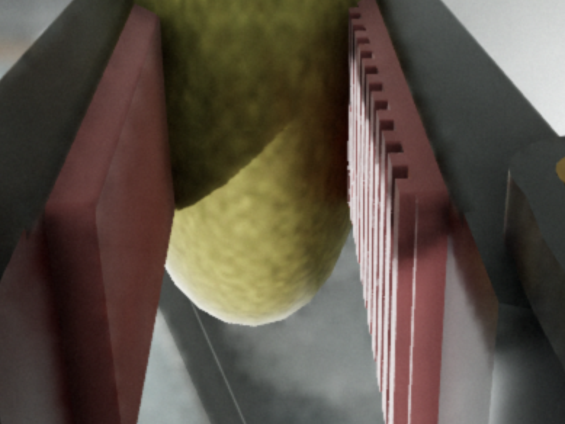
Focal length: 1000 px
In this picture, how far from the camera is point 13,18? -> 393 millimetres.
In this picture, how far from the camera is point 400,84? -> 79 millimetres.
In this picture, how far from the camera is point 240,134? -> 98 millimetres.
